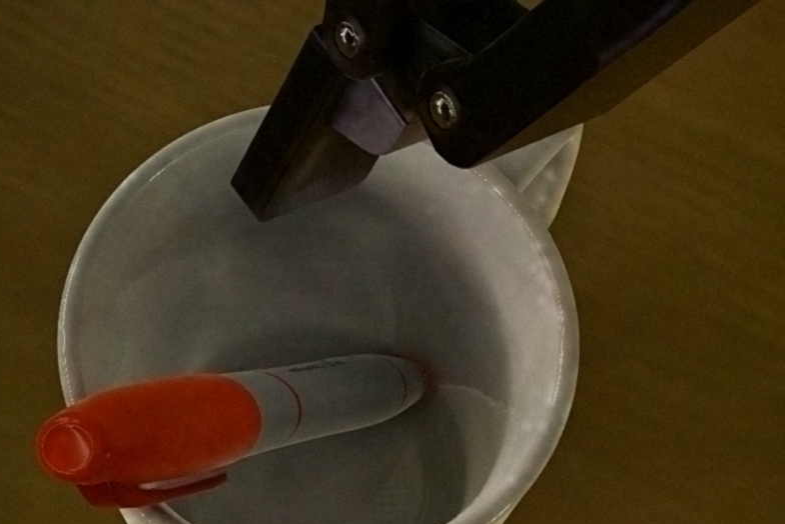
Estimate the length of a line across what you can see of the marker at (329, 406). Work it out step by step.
Real span ≈ 1.5 cm
Endpoints: (317, 361), (336, 433)
Span in the image = √((336 − 317)² + (433 − 361)²) = 74 px
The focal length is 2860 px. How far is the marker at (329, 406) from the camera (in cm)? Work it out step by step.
Distance from the camera = focal length × real span ÷ span in the image = 2860 × 1.5 ÷ 74 = 58.0 cm
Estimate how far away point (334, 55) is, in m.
0.388
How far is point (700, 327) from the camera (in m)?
0.621
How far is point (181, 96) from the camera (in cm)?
64.1
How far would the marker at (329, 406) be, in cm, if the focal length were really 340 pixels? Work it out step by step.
Distance from the camera = focal length × real span ÷ span in the image = 340 × 1.5 ÷ 74 = 6.9 cm
